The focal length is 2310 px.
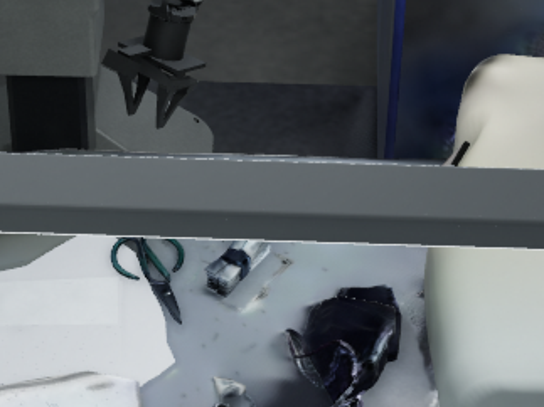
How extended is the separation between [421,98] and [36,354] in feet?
5.403

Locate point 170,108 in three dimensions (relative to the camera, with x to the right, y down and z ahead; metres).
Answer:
(-0.136, -0.128, 3.101)

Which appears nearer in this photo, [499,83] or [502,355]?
[502,355]

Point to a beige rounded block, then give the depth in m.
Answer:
(543, 359), 2.769 m

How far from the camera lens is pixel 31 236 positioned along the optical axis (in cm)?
315.8

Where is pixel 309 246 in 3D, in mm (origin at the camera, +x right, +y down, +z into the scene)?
(50, 58, 3149)

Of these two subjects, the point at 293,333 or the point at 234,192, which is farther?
the point at 293,333

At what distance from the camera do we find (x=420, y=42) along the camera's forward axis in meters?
4.517

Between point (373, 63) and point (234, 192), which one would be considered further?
point (373, 63)

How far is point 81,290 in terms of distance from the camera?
10.080 feet

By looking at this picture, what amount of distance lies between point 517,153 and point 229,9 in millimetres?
1907

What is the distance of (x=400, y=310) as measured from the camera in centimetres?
305.9

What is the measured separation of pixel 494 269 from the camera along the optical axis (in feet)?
9.461

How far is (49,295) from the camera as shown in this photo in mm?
3065

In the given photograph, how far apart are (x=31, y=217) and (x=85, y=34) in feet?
5.108

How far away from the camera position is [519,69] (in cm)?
317.9

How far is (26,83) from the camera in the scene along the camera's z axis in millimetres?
3547

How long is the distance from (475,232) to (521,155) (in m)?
1.138
